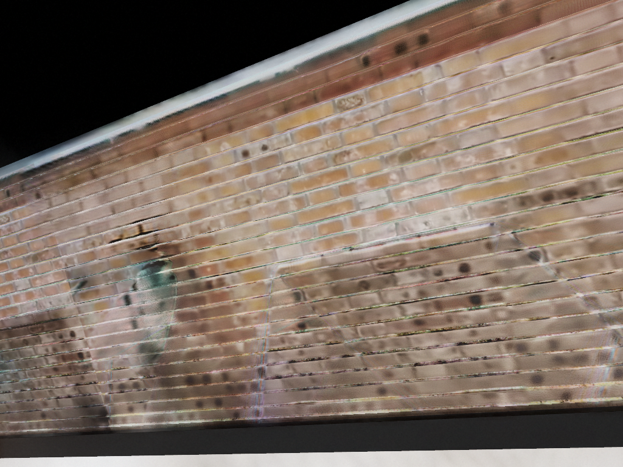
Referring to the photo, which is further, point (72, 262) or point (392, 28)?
point (72, 262)

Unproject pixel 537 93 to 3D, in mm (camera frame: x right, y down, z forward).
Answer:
(692, -428, 1305)

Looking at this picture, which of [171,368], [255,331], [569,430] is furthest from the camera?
[171,368]

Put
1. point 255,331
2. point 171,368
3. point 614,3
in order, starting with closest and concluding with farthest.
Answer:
1. point 614,3
2. point 255,331
3. point 171,368

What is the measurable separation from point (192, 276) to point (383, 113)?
104.1 centimetres

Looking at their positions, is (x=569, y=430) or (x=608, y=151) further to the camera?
(x=569, y=430)

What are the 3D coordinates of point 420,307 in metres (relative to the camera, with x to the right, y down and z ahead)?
(0.389, 0.264, 1.524)

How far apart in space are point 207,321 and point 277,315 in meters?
0.341

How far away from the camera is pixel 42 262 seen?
7.031ft

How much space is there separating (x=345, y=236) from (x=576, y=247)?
74.6 cm

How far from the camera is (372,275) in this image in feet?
5.113

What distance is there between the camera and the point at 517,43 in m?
1.303

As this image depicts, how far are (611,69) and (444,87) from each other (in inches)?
18.21

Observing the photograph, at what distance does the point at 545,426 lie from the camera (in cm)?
140.7

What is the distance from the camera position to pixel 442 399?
1545 millimetres

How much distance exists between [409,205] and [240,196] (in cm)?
66.4

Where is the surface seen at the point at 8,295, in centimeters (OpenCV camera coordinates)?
(-161.3, 33.2, 227.0)

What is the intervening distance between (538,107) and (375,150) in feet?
1.704

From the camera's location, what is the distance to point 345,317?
1.627 metres

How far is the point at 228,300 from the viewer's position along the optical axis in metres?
1.797

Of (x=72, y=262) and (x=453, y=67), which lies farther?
(x=72, y=262)

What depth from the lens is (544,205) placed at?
1341 mm

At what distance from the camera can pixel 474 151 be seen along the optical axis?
1.388m
